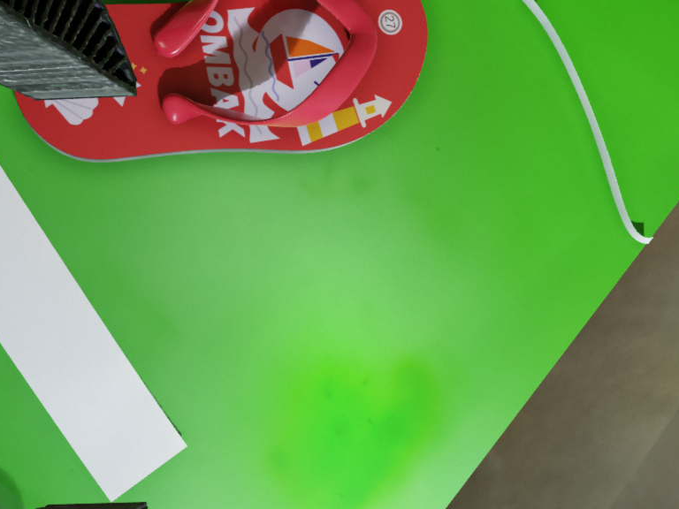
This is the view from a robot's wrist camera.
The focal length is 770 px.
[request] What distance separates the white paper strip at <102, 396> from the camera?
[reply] 31.7 centimetres
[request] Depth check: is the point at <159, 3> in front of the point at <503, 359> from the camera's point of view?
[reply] Yes
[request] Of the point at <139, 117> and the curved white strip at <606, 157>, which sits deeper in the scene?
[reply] The curved white strip at <606, 157>
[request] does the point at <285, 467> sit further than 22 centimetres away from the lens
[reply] Yes
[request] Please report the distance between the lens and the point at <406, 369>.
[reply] 36.2 centimetres
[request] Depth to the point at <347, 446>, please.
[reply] 35.3 centimetres
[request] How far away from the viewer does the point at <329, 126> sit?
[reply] 33.0 centimetres
